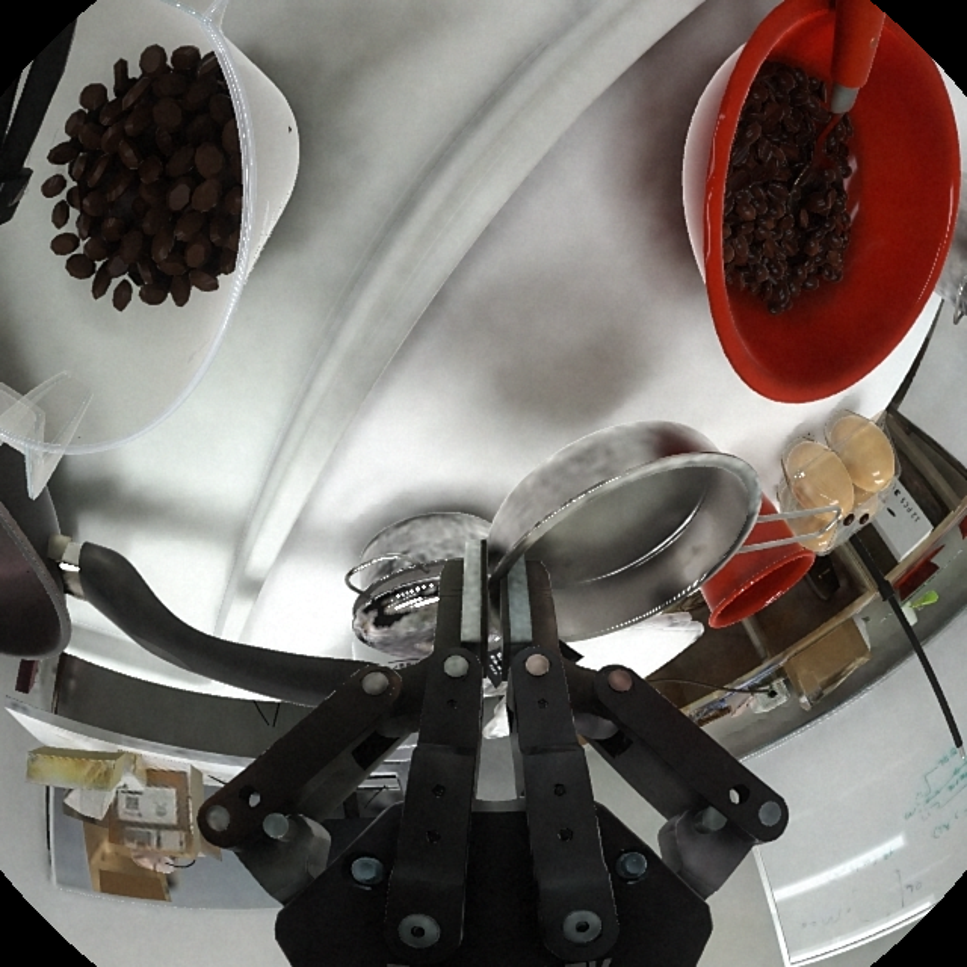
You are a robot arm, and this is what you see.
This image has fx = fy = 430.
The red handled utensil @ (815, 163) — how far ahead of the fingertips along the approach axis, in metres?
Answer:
0.059 m
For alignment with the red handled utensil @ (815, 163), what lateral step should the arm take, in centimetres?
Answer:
right by 12.4 cm
